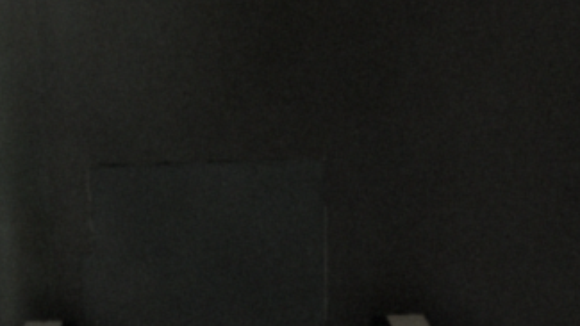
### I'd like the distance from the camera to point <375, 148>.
Depth: 151 mm.

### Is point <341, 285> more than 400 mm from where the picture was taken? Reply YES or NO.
NO

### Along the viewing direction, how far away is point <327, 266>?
Roughly 154 mm.

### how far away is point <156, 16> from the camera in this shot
Looks like 145 mm.

